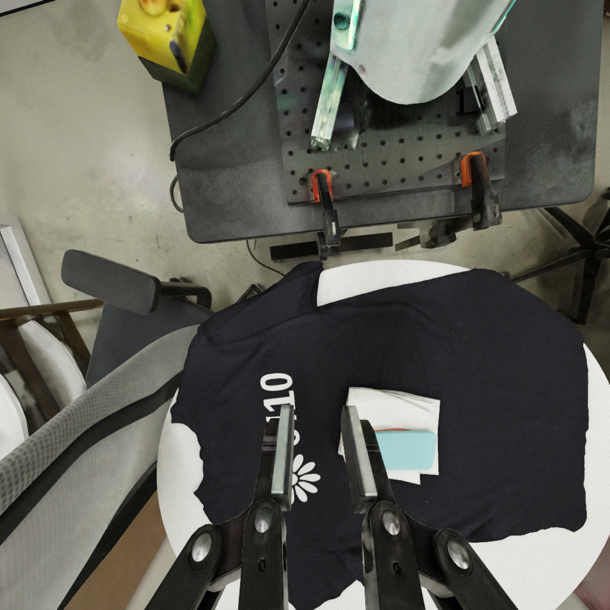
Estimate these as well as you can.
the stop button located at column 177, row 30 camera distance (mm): 217
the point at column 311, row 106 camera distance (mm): 261
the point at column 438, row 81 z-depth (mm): 209
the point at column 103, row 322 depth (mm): 645
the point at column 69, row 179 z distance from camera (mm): 1024
